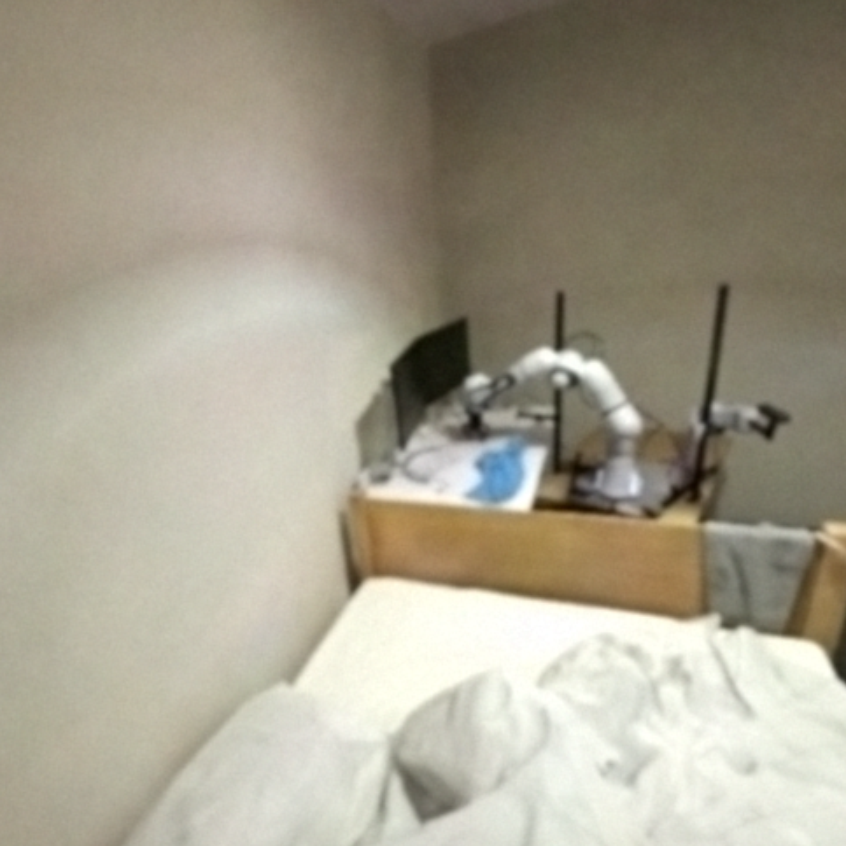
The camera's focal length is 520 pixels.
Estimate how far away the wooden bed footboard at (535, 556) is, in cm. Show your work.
Real size ≈ 124.5 cm
Edge pixels: (354, 538), (705, 574)
Apparent size = √((705 - 354)² + (574 - 538)²) = 353 px
Distance = focal length · real size / apparent size = 520 · 124.5 / 353 = 183.4 cm
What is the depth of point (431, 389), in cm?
272.1
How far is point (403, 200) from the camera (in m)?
2.675
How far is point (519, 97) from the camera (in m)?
2.797
